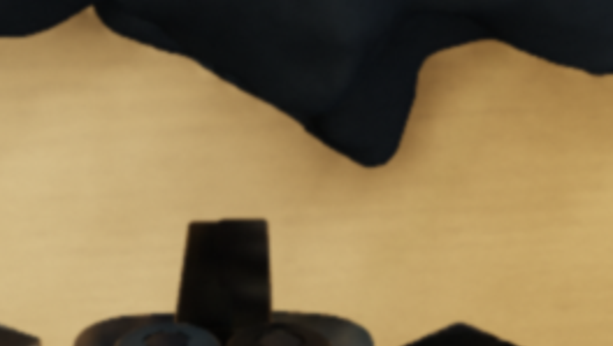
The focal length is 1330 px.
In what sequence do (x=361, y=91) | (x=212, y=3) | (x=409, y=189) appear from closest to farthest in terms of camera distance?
(x=212, y=3) < (x=361, y=91) < (x=409, y=189)

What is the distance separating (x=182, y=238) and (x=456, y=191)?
63 mm

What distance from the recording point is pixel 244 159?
0.984ft

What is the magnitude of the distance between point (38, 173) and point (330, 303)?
0.240 ft

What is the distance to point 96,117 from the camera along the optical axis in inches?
11.70

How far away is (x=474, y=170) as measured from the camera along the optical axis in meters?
0.303

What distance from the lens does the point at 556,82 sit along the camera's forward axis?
301mm

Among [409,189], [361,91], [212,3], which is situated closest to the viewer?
[212,3]

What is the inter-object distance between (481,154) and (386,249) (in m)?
0.030

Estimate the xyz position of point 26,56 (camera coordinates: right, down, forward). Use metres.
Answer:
(-0.062, -0.026, 0.294)

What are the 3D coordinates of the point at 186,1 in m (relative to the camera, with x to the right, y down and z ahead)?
(-0.020, -0.029, 0.220)

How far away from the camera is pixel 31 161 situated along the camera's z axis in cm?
29.8

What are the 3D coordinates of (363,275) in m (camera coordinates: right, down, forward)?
(0.013, 0.023, 0.305)

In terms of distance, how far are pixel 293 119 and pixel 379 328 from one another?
0.052 meters

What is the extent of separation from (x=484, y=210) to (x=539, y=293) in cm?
2.4

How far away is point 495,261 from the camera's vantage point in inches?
12.05

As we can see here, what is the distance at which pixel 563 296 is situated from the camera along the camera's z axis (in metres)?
0.308

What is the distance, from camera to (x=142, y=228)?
0.301m

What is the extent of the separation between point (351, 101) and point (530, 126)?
0.177 feet

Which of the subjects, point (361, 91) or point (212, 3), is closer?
point (212, 3)

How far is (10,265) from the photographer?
0.301 meters
